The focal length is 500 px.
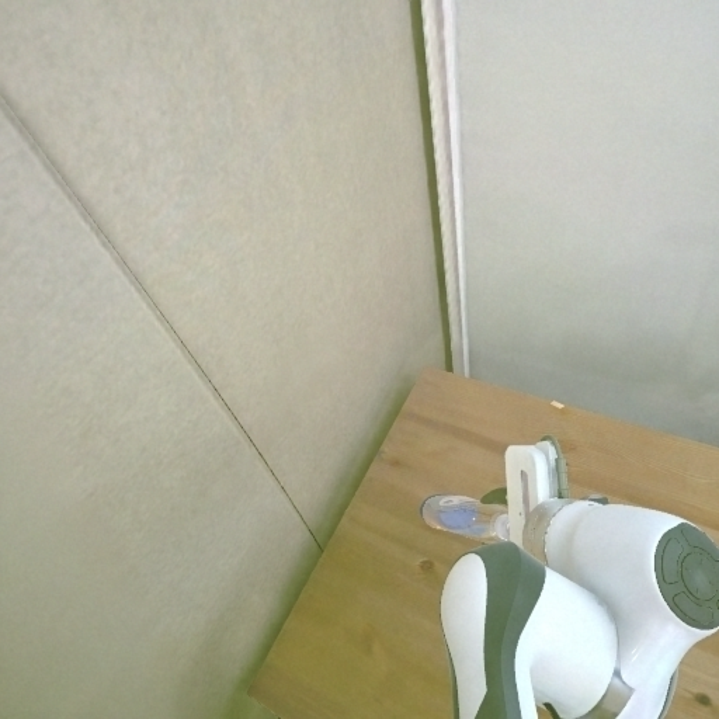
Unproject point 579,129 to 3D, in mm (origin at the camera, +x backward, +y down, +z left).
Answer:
(-912, -416, -399)

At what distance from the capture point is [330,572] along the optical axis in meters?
0.930

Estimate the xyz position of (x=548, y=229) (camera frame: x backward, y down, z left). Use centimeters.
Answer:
(-109.3, -28.2, -41.1)

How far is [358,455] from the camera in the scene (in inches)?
44.68

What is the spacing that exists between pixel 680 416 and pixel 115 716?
1370mm

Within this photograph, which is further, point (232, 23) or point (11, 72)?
point (232, 23)

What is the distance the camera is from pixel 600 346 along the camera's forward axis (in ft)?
4.165

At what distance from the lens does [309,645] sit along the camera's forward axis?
2.815 ft

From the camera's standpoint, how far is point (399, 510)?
98.2 centimetres

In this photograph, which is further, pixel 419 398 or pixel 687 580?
pixel 419 398

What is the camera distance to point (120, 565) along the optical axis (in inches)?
21.99

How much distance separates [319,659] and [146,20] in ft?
2.967

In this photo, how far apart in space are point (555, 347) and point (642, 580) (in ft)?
3.471

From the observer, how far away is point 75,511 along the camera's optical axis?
491mm

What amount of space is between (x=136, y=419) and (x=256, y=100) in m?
0.395

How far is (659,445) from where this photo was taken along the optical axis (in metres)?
0.966
